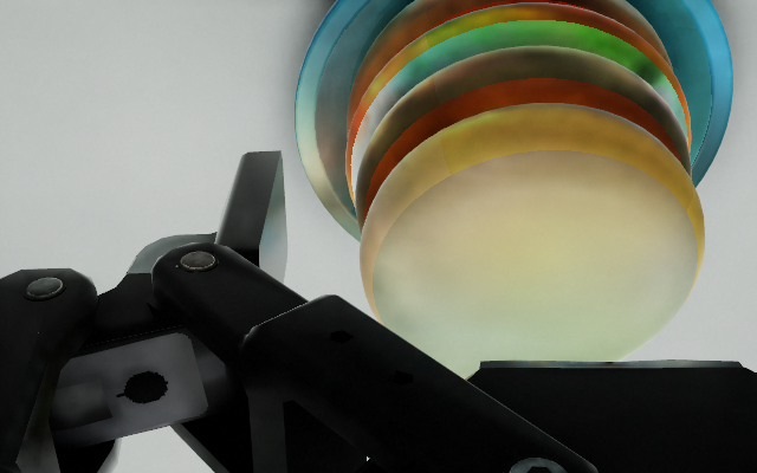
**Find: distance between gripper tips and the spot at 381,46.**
3.9 cm.

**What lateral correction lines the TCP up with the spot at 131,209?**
9.1 cm to the left.

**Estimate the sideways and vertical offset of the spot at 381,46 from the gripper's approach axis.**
2.6 cm to the left / 1.7 cm up.

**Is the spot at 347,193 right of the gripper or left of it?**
Left.

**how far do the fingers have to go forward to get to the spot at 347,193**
3.6 cm.

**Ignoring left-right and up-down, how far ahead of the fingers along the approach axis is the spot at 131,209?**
5.2 cm.

